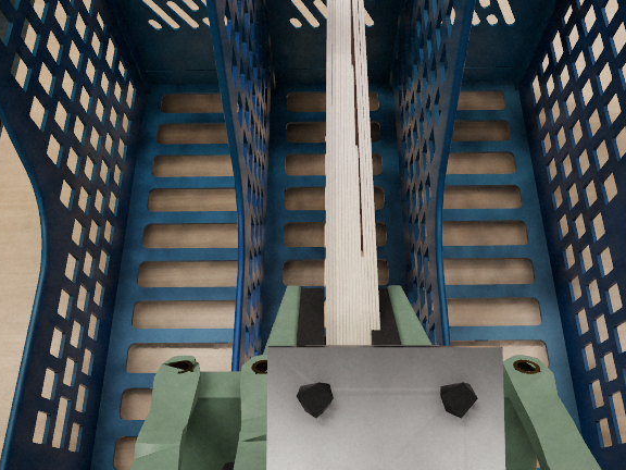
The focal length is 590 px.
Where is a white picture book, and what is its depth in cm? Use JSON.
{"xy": [353, 302], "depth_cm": 16.8}
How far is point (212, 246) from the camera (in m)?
0.347
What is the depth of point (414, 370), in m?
0.067
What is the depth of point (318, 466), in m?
0.067
